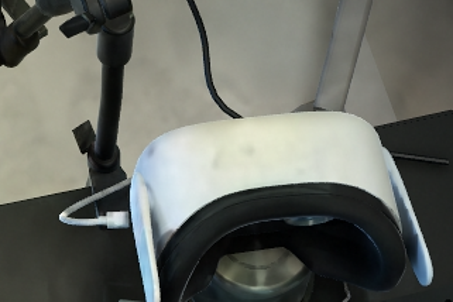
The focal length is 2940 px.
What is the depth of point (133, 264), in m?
2.04
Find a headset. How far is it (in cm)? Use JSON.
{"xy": [232, 177], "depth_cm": 188.6}
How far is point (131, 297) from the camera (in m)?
2.03
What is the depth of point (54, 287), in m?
2.03
